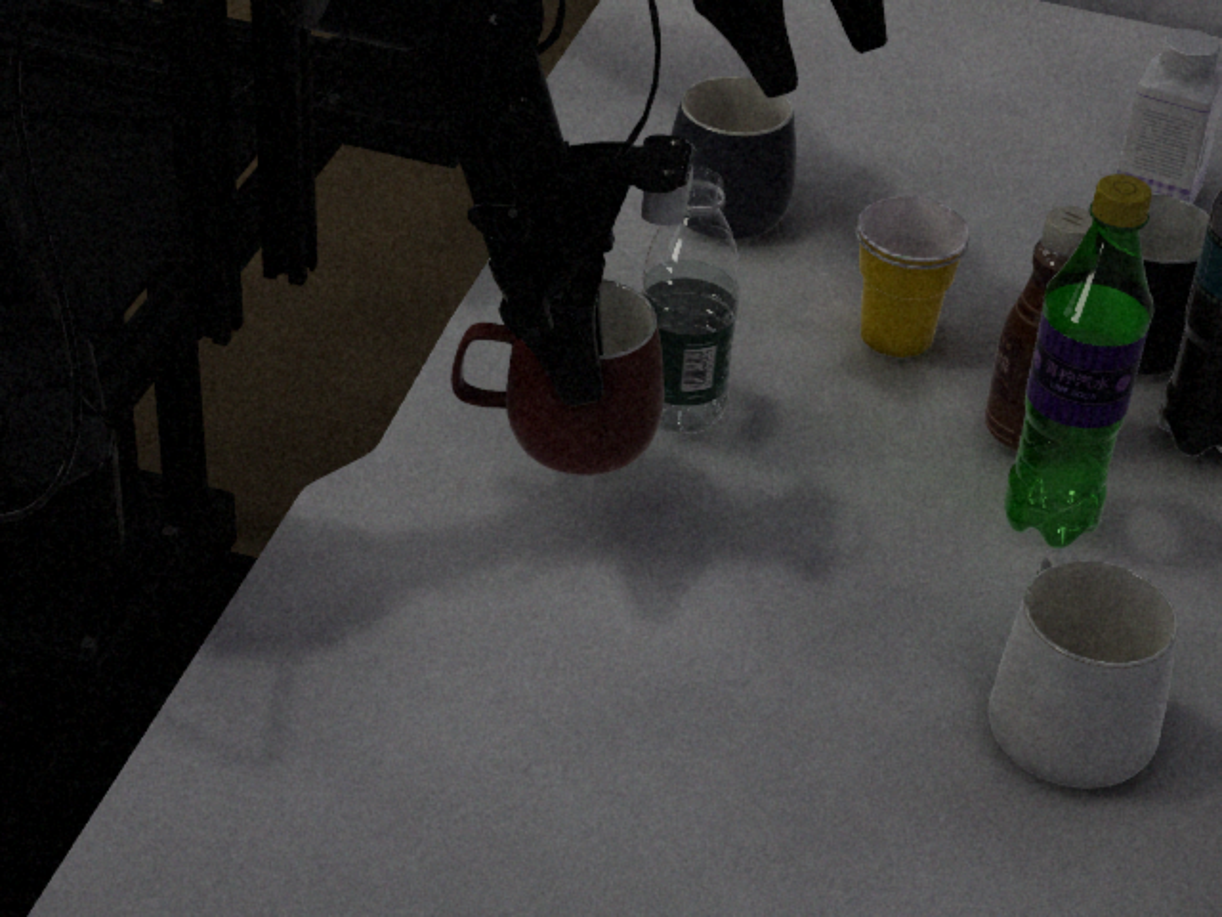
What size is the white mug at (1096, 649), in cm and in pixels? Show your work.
Real span ≈ 12.3 cm
Edge pixels: (1052, 783), (1124, 567)
Span in pixels = √((1124 - 1052)² + (783 - 567)²) = 228 px
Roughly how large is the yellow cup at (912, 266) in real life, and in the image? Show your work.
Real span ≈ 10.4 cm
Edge pixels: (912, 197), (912, 354)
Span in pixels = 354 - 197 = 157 px
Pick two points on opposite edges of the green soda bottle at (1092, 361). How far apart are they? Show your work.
Real span ≈ 6.0 cm
Edge pixels: (1035, 347), (1137, 373)
Span in pixels = √((1137 - 1035)² + (373 - 347)²) = 105 px
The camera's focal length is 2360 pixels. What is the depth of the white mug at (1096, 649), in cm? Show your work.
Distance = focal length · real span / span in pixels = 2360 · 12.3 / 228 = 127.3 cm
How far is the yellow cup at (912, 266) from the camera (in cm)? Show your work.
Distance = focal length · real span / span in pixels = 2360 · 10.4 / 157 = 156.3 cm
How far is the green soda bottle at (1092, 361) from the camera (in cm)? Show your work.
Distance = focal length · real span / span in pixels = 2360 · 6.0 / 105 = 134.9 cm
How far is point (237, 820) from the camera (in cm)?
122.5
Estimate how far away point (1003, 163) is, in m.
1.767
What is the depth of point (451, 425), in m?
1.488
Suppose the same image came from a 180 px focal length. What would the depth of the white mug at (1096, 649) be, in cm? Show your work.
Distance = focal length · real span / span in pixels = 180 · 12.3 / 228 = 9.7 cm
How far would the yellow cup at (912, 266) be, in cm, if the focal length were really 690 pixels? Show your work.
Distance = focal length · real span / span in pixels = 690 · 10.4 / 157 = 45.7 cm
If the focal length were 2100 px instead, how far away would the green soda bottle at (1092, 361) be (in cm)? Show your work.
Distance = focal length · real span / span in pixels = 2100 · 6.0 / 105 = 120.0 cm
